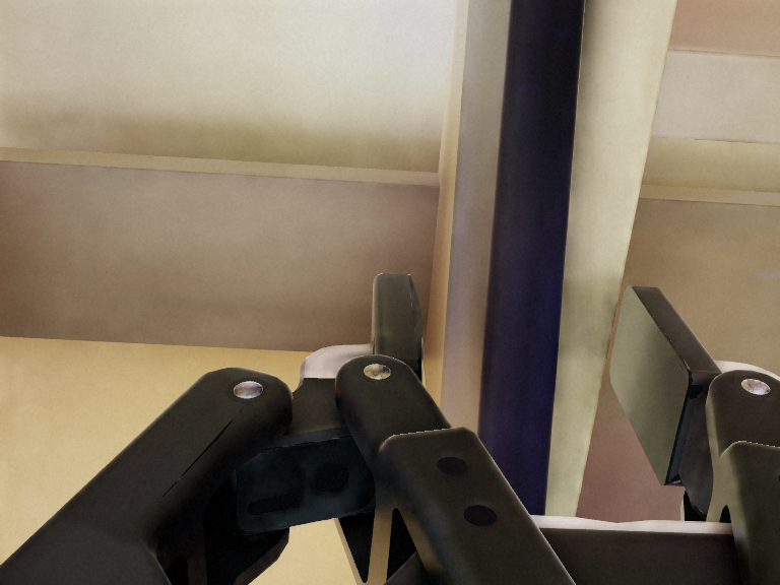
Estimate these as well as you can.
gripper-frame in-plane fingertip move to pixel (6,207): Left by 20.2 cm, down by 5.7 cm.
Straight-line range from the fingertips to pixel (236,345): 29.0 cm.
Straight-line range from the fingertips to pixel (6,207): 31.8 cm.
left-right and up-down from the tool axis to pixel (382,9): Left by 2.3 cm, up by 2.7 cm.
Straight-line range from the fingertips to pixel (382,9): 28.8 cm.
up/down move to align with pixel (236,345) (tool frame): Down by 13.2 cm.
